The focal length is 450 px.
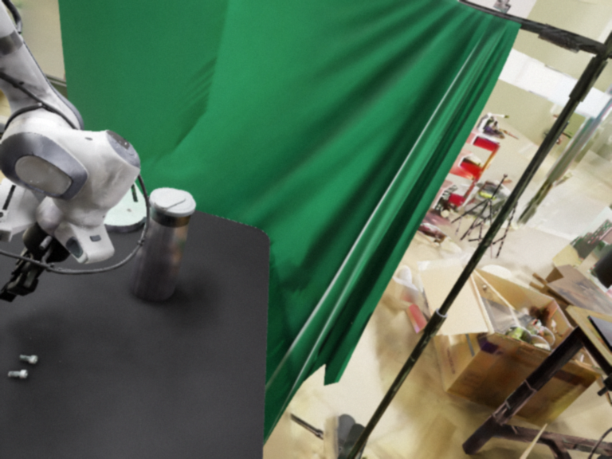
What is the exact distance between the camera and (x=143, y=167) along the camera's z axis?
4.773 ft

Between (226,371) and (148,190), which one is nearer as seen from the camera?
(226,371)

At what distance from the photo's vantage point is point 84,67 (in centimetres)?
146.5

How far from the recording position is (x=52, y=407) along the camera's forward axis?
0.698m

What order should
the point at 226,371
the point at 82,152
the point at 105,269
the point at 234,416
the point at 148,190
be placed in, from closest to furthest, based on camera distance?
the point at 82,152 < the point at 105,269 < the point at 234,416 < the point at 226,371 < the point at 148,190

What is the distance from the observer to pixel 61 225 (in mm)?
677

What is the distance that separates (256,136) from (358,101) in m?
0.296

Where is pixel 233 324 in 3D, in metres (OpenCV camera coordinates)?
(-0.159, 0.210, 0.984)

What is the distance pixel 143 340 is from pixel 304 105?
2.184ft

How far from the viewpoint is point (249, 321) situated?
101.0cm

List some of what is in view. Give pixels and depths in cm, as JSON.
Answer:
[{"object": "white lid", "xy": [158, 198], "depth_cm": 84.5}]

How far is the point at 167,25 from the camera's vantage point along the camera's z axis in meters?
1.229

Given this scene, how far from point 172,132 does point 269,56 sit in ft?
1.337

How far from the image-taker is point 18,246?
94.4cm

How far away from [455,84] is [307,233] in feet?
1.828

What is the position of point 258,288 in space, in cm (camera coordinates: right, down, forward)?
(-11.8, 14.8, 111.5)

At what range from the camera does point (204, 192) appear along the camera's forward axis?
52.92 inches
